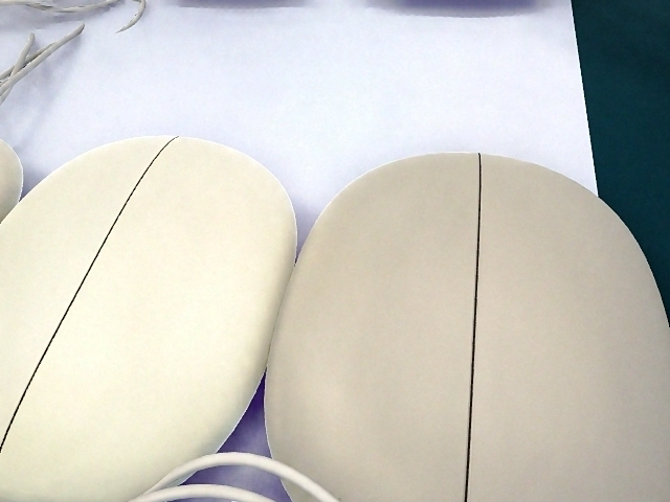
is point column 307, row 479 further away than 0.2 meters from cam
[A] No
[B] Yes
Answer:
A
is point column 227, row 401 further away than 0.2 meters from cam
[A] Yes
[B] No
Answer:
B
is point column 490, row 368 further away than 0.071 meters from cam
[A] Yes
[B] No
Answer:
A
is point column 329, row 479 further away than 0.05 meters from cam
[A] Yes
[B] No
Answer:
A
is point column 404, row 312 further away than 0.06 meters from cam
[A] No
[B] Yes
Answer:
B
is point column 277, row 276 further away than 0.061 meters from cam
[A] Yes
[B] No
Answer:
A
